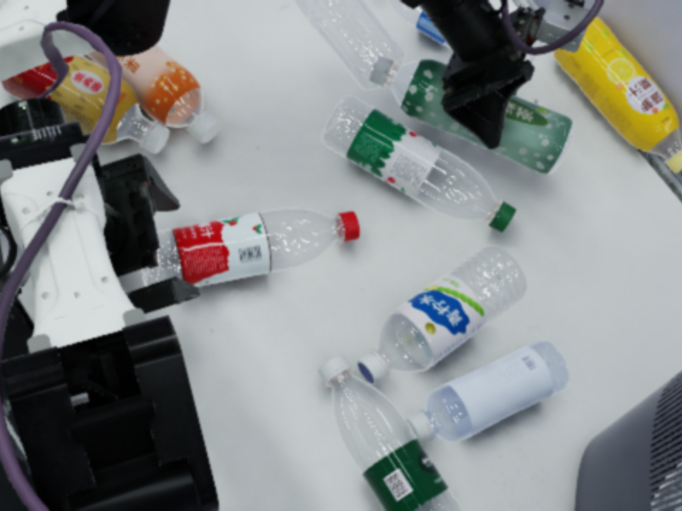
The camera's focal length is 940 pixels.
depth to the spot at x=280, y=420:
93.2 centimeters
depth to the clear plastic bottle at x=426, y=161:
100.4 centimeters
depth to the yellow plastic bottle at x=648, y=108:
108.2 centimeters
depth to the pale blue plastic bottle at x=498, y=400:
91.9 centimeters
